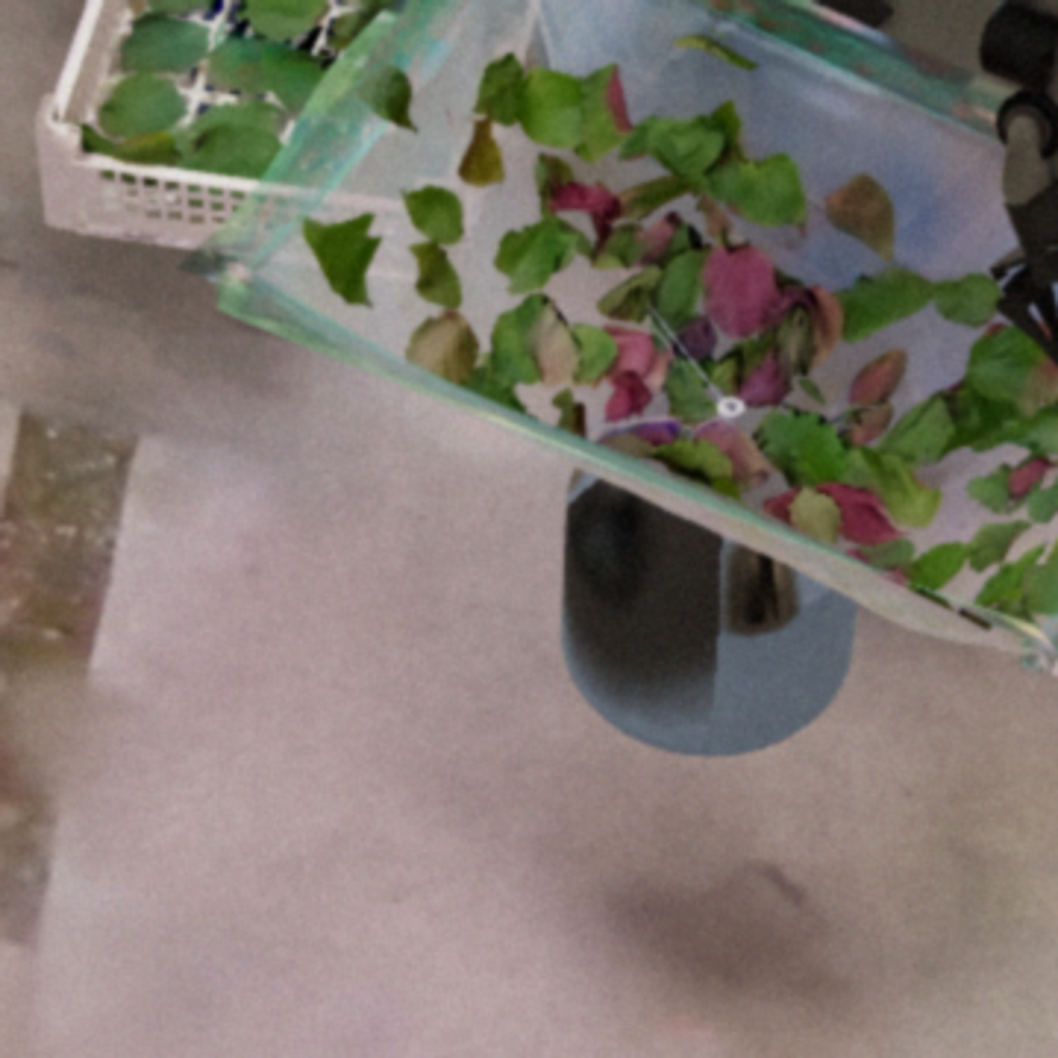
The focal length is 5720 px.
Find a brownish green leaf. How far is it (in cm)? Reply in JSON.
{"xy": [865, 195], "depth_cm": 480.0}
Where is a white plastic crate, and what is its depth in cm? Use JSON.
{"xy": [192, 224], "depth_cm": 496.6}
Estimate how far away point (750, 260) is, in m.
4.806
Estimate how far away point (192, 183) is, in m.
4.908
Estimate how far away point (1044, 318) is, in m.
4.642
